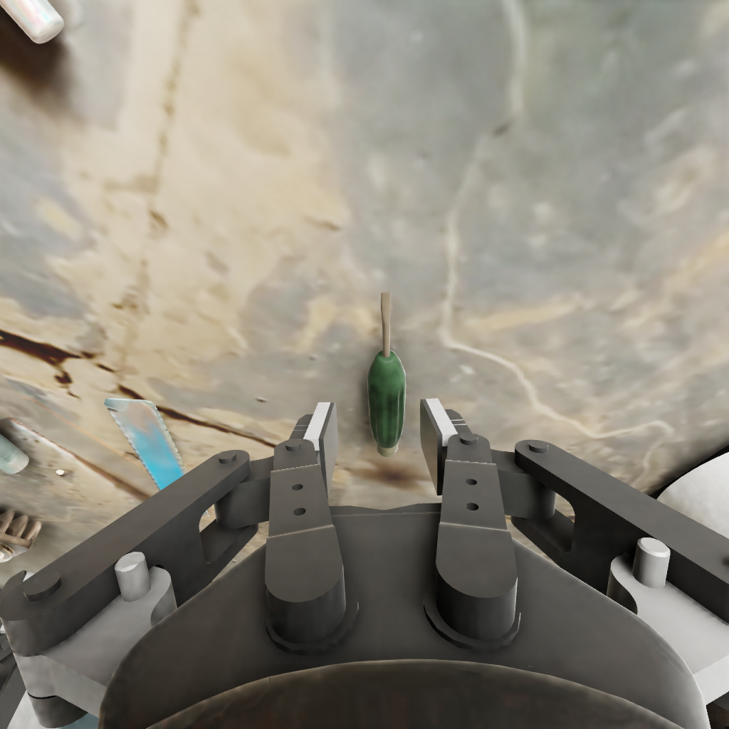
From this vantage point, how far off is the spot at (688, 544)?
about 2.8 inches
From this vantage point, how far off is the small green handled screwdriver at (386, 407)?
about 6.3 inches
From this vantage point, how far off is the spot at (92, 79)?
about 3.7 inches
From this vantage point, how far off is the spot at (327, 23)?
about 3.4 inches
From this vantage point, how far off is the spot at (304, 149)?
about 4.1 inches
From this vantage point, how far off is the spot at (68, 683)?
about 2.5 inches
